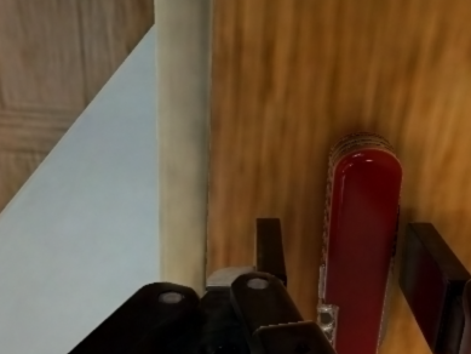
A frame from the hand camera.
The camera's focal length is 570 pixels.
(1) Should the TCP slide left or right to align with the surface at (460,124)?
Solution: Right.
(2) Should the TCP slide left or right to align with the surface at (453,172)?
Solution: Right.
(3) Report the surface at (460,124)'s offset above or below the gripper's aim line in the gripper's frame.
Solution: The gripper should go 36 mm up.
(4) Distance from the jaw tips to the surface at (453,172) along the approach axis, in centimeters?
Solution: About 1 centimeter.
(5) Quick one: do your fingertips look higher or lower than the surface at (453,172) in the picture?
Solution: The fingertips are lower in the picture.
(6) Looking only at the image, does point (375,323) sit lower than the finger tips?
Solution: Yes.
